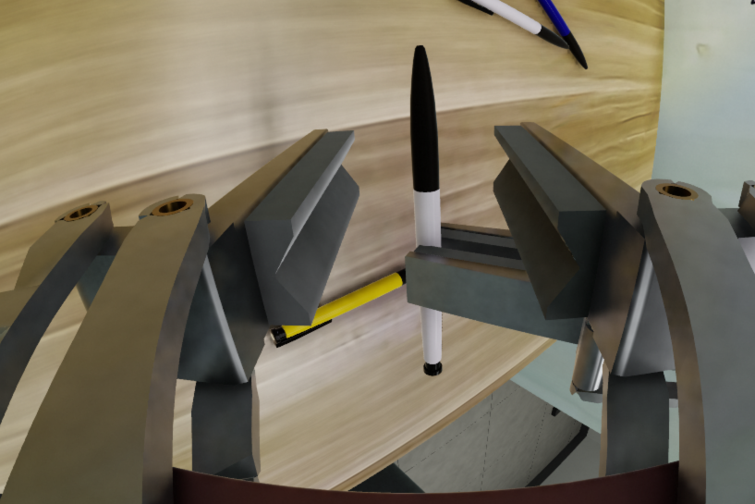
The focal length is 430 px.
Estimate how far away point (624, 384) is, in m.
0.054
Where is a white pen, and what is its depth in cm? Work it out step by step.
Position in the image: (427, 127)
Edges: (420, 45), (429, 245)
Apparent size = √((429 − 420)² + (245 − 45)²) = 200 px
Actual size ≈ 7.3 cm
Depth = focal length × actual size / apparent size = 430 × 7.3 / 200 = 15.7 cm
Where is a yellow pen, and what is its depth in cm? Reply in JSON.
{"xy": [279, 338], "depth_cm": 22.8}
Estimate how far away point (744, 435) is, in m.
0.016
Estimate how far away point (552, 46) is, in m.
0.326
